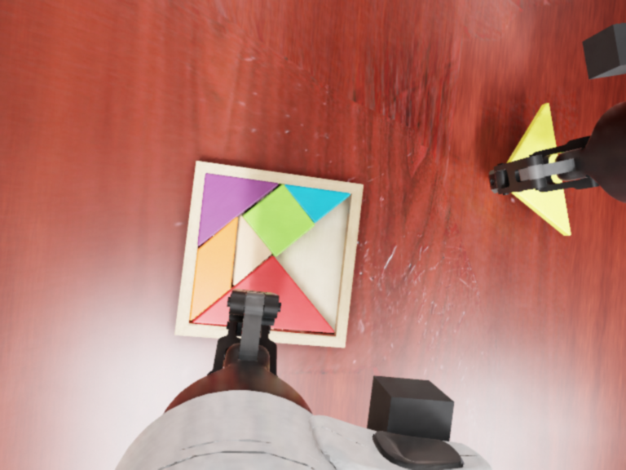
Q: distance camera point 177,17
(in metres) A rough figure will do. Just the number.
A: 0.43
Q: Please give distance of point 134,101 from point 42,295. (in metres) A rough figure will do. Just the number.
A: 0.19
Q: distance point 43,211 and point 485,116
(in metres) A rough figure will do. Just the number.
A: 0.44
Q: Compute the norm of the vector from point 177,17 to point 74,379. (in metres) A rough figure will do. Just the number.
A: 0.34
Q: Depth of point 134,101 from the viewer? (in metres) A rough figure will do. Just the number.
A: 0.42
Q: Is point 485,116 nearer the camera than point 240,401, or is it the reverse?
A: point 240,401
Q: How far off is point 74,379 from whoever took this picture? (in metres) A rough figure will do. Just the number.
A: 0.42
